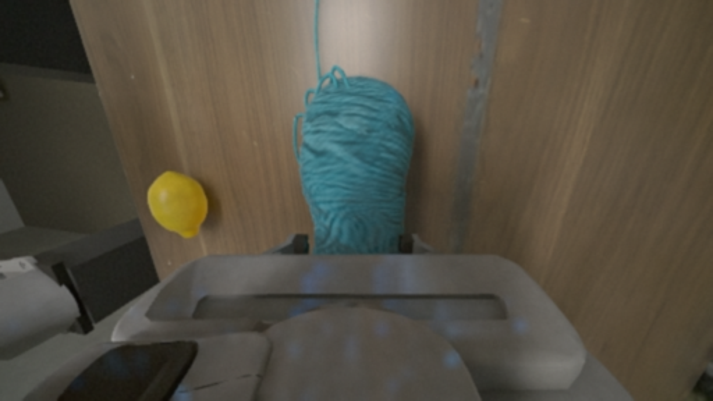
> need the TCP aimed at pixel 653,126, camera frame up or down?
Should be up.
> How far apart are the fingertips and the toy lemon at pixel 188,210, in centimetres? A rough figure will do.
The toy lemon is 22 cm away.
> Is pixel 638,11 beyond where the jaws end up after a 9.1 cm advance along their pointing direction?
no
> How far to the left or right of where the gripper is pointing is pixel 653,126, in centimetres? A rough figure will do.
It's 26 cm right.
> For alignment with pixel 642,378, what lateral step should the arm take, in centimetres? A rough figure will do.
Roughly 34 cm right.
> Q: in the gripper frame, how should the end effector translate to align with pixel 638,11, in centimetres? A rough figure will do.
Adjust 22 cm right and 18 cm up.
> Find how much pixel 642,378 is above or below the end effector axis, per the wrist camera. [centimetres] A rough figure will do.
19 cm down in the wrist view.
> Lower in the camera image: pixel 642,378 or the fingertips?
In the camera image, pixel 642,378 appears lower than the fingertips.
